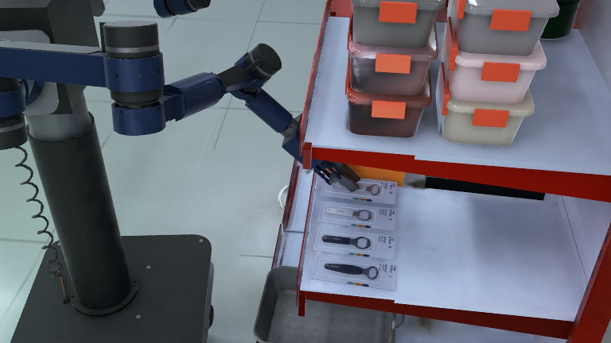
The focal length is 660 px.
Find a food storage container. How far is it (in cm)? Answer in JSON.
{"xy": [387, 71], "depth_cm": 95.4}
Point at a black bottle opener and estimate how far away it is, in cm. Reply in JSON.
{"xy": [349, 242], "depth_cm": 131.0}
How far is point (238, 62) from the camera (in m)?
1.257
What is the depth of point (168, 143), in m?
3.236
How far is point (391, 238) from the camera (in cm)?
132.8
